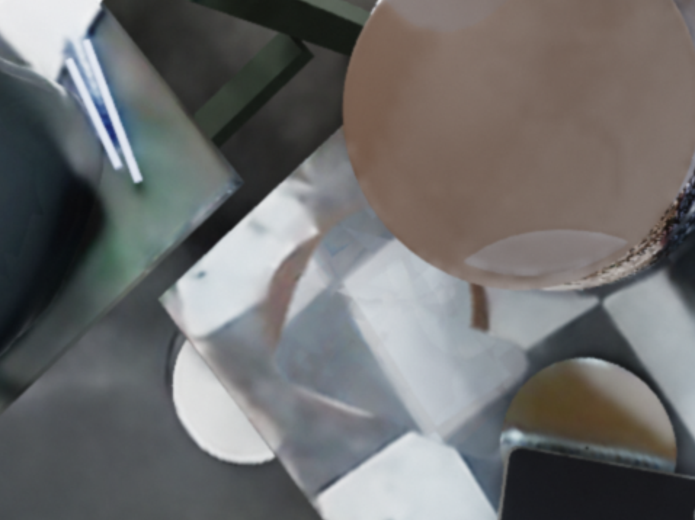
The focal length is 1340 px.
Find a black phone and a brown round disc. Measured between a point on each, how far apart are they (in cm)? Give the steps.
Black phone: at (564, 488), depth ≈ 92.2 cm
Brown round disc: at (572, 82), depth ≈ 83.8 cm
Gap in the image plane ≈ 27.6 cm
Depth gap = 92.2 - 83.8 = 8.4 cm
Distance = √(gap in the image plane² + depth gap²) = √(27.6² + 8.4²) = 28.8 cm
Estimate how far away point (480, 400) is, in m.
0.96
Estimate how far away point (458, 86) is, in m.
0.86
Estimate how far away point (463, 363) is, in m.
0.96
